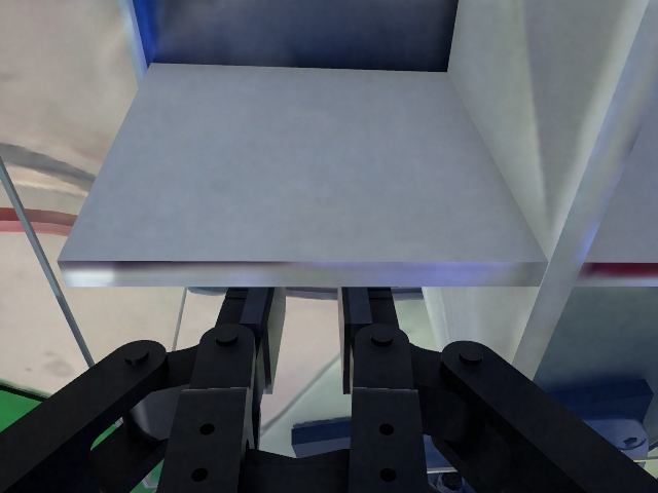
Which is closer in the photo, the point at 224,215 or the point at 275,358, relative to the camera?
the point at 224,215

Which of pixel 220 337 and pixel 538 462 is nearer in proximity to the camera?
pixel 538 462

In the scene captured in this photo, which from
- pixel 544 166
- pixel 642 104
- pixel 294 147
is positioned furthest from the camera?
pixel 294 147

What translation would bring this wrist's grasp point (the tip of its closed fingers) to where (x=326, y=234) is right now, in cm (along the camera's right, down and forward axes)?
(0.5, -1.6, -5.3)

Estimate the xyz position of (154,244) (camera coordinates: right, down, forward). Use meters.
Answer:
(-0.032, 0.000, 0.099)

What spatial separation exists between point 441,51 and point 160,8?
0.082 metres

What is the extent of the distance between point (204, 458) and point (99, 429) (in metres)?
0.028

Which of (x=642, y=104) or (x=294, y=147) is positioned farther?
(x=294, y=147)

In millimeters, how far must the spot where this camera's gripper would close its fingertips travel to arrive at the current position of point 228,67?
71

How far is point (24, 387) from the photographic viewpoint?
0.922ft

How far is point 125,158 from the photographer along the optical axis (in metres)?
0.120

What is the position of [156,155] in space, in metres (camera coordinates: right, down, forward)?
(-0.039, -0.020, 0.122)

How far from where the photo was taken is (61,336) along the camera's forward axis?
0.257m

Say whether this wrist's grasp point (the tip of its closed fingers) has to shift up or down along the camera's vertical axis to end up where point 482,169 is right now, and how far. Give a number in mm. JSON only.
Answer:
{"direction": "up", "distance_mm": 31}

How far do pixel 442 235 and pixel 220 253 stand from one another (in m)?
0.043

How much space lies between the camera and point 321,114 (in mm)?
141

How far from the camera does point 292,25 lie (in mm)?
155

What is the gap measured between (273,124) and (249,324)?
0.050 meters

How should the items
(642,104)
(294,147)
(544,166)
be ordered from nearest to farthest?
1. (642,104)
2. (544,166)
3. (294,147)

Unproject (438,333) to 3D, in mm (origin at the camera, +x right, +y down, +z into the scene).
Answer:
(38, 30, 187)

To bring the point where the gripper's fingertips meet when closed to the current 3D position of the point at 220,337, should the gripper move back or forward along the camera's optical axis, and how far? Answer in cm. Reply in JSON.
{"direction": "back", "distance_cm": 4.0}

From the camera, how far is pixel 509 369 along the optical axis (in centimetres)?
11.1

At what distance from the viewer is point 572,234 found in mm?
97

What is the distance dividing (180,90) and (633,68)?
0.362ft

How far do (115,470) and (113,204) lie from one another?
55 mm

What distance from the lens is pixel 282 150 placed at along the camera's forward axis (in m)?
0.127

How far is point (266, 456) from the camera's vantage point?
94mm
